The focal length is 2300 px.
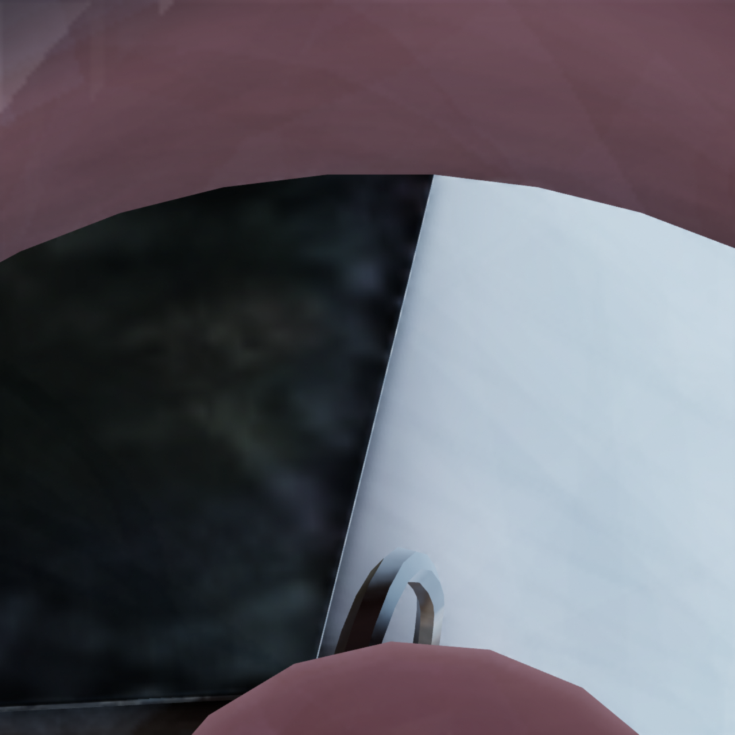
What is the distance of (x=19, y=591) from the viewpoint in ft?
1.466

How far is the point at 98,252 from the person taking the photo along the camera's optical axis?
0.468m

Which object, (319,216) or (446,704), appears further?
(319,216)

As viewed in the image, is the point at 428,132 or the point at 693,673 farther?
the point at 693,673

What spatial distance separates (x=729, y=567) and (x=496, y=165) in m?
0.224

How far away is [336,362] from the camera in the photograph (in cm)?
46.2

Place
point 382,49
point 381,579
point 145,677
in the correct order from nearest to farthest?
point 382,49, point 381,579, point 145,677

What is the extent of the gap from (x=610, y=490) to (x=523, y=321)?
39 millimetres

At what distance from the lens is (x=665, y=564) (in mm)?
459

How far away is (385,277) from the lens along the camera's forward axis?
1.532 ft

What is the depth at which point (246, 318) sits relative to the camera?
1.522ft

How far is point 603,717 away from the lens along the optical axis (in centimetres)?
17.5

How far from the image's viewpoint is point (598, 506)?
462mm

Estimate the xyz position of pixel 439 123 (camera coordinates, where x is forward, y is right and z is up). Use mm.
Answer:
(230, 7, 24)

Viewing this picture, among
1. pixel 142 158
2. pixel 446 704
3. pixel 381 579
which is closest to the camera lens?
pixel 446 704

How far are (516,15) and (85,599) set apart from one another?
28.6cm

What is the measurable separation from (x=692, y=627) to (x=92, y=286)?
13.8 centimetres

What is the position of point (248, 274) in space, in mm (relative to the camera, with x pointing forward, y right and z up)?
(467, -24, 19)

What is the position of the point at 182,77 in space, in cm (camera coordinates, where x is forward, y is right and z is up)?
(19.6, -1.6, 2.5)

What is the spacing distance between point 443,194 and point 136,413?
3.16 inches

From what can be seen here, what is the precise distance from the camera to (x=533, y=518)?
46.1cm

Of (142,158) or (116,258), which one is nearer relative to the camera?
(142,158)

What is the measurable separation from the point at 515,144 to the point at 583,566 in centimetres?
23.2
